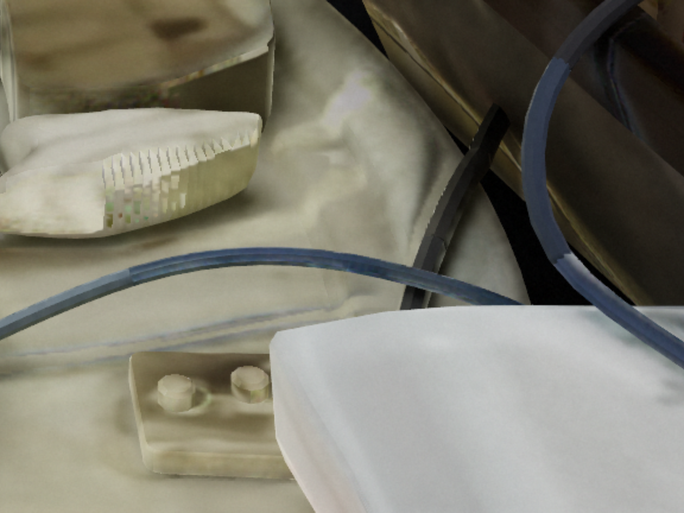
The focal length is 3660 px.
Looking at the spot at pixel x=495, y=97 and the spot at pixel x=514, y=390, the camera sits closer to the spot at pixel x=514, y=390.
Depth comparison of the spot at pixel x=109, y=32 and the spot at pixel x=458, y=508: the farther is the spot at pixel x=109, y=32.
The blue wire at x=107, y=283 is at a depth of 0.664m.
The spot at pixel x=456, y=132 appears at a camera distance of 0.771m.
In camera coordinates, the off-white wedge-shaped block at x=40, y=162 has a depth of 0.691m.
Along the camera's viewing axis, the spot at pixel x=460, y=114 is 0.760m out.
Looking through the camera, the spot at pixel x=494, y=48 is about 0.709m away.
